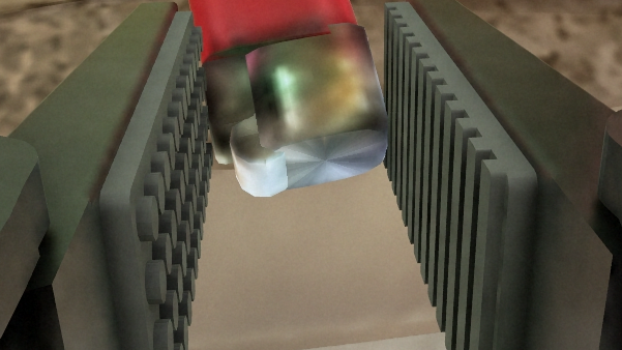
depth from camera for point column 286, row 89

About 10.4cm.

closest to cam between point column 146, row 19 and point column 339, row 342?

Point column 146, row 19.

I'd like to know which is nearer the camera: point column 203, row 205 or point column 265, row 273.

Point column 203, row 205.

